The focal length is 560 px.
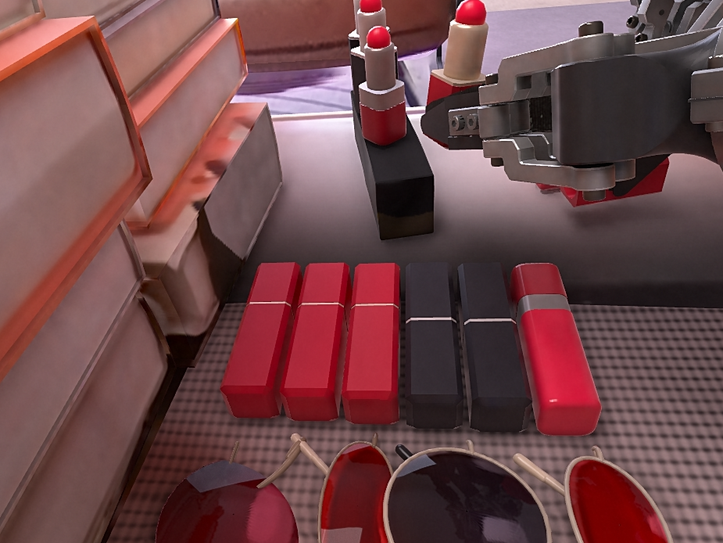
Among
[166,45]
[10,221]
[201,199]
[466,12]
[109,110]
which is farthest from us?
[166,45]

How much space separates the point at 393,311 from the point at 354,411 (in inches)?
1.82

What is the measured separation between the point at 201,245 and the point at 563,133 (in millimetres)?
166

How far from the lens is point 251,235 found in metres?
0.311

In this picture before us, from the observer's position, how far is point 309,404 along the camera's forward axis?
210mm

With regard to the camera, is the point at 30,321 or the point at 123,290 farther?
the point at 123,290

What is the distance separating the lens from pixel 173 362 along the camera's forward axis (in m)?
0.243

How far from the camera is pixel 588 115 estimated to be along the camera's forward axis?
0.134 m

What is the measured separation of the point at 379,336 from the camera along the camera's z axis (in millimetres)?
223

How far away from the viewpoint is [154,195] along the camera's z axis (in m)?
0.244

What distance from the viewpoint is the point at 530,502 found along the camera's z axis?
0.184m

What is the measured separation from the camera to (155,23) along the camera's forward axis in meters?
0.270

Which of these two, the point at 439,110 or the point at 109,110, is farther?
the point at 439,110

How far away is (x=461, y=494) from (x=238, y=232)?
174 mm

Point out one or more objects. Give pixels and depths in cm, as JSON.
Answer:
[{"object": "black lipstick", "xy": [435, 304], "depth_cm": 23.4}, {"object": "black round sunglasses", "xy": [484, 522], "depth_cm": 17.5}, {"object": "dark pink sunglasses", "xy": [222, 542], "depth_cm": 17.9}]

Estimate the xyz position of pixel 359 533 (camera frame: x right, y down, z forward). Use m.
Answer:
(-0.001, 0.083, 0.176)

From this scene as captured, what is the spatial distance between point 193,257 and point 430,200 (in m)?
0.124

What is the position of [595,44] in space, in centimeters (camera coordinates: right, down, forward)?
(5.5, -5.3, 13.1)
